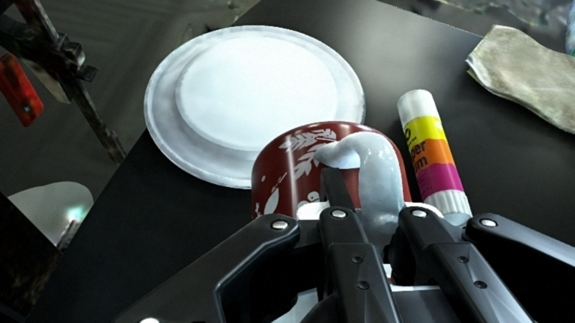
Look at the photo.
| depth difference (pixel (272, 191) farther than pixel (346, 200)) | 2.5 inches |
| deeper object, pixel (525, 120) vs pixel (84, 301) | pixel (525, 120) |
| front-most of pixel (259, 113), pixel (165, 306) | pixel (165, 306) |
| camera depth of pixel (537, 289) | 4.7 inches |
